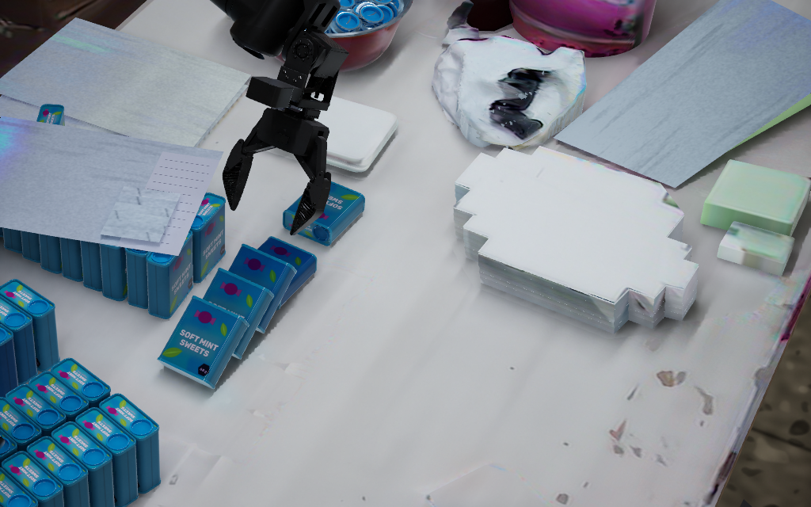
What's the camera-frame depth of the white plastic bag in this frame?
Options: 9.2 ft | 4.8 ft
9.2 ft

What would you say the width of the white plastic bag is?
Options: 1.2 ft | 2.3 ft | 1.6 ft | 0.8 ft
0.8 ft

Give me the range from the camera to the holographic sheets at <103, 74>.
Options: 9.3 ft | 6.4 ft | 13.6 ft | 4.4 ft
9.3 ft

